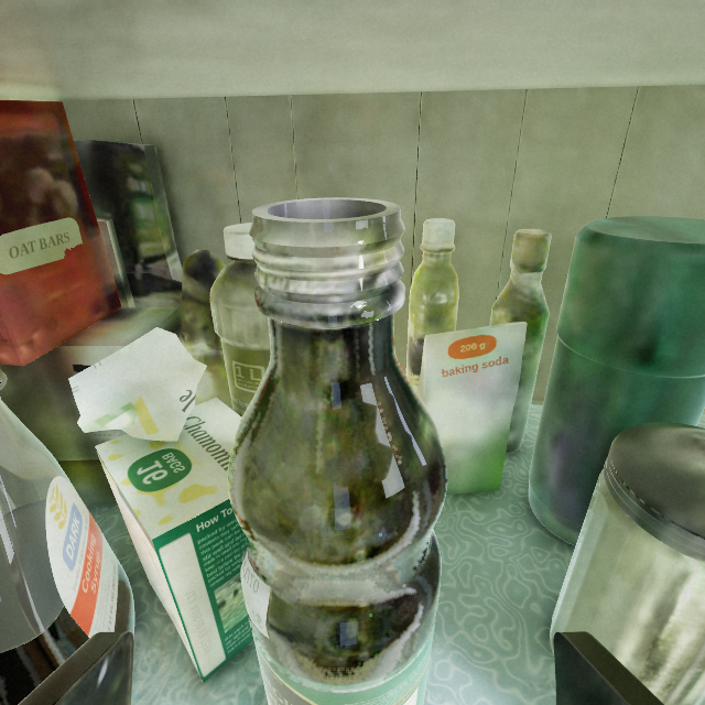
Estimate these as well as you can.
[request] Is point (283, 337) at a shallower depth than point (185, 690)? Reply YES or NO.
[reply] YES
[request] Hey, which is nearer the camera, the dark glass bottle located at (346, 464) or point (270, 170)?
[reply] The dark glass bottle located at (346, 464)
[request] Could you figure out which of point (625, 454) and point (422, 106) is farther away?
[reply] Point (422, 106)
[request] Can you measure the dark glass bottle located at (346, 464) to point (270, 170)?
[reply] 13.6 inches
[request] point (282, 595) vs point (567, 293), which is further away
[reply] Point (567, 293)
